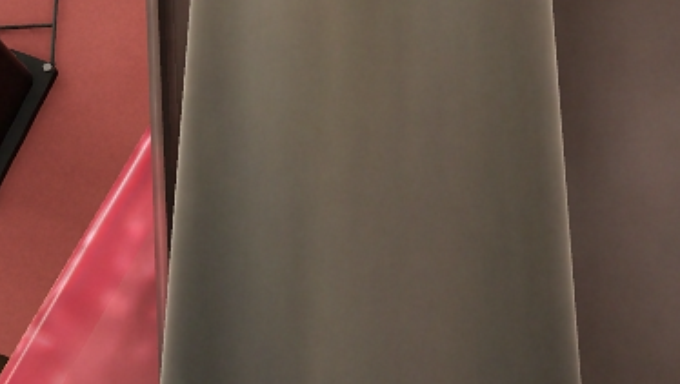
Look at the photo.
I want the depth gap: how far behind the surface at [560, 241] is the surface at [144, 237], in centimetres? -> roughly 11.6 cm
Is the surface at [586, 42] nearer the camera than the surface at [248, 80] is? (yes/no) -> no
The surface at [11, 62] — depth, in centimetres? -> roughly 111.4 cm
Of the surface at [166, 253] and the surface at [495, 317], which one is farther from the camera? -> the surface at [166, 253]
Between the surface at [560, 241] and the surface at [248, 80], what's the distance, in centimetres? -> roughly 6.4 cm
